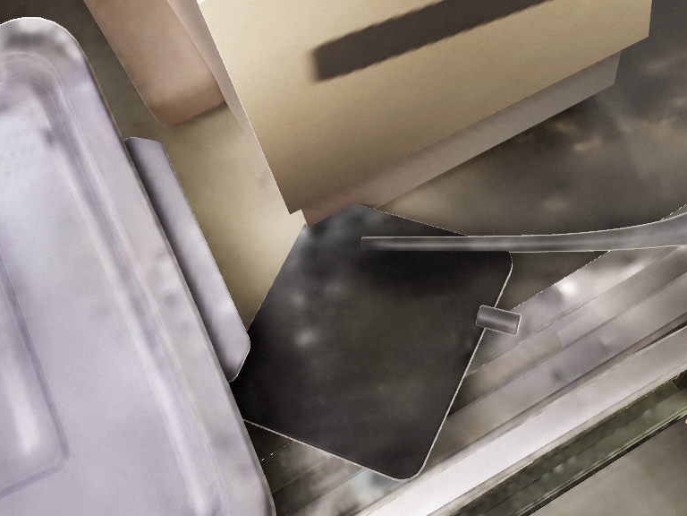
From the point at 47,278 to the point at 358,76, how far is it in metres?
0.168

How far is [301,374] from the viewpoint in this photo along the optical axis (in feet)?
1.185

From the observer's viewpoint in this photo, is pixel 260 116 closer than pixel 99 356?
Yes

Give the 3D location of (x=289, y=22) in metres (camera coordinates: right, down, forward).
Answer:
(-0.019, -0.083, 0.276)

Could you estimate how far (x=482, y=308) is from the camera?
1.169ft

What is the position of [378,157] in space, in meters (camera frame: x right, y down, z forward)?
(0.016, -0.047, 0.367)

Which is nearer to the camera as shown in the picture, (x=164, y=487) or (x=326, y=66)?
(x=326, y=66)

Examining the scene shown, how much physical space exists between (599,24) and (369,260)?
5.98 inches

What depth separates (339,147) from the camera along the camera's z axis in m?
0.347

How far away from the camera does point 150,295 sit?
0.343m

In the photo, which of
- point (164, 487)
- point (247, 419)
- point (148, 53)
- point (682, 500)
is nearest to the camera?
point (164, 487)

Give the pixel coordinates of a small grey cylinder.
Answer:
(496, 320)

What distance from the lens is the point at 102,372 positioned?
34.0 centimetres

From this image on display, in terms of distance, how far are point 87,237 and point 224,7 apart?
14.8cm

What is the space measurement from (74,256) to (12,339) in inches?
1.84

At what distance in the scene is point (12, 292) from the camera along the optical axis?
1.151 ft

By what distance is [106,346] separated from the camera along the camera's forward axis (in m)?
0.343

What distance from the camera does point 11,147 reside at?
373 mm
